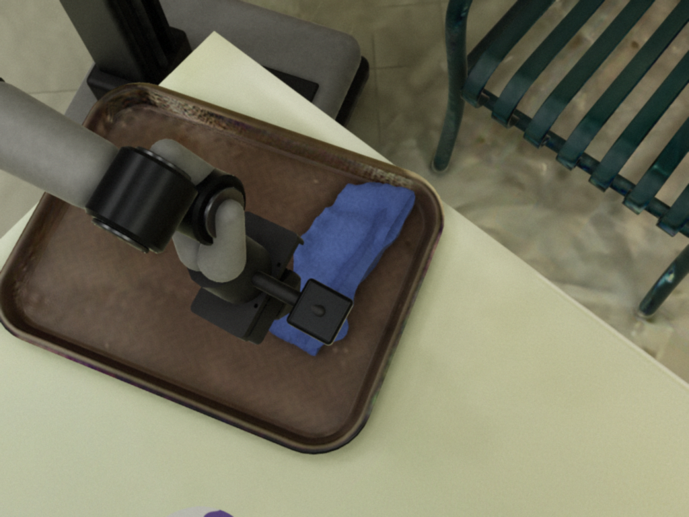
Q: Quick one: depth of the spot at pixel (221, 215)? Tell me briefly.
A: Looks like 680 mm.
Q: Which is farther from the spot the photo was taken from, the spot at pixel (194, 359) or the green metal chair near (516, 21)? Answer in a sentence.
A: The green metal chair near (516, 21) is the more distant one.
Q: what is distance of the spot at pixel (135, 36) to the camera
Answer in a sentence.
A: Its depth is about 1440 mm.
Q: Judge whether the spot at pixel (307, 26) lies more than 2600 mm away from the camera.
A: no
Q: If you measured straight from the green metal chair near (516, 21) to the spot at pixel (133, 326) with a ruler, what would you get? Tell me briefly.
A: Around 828 mm, point to point.
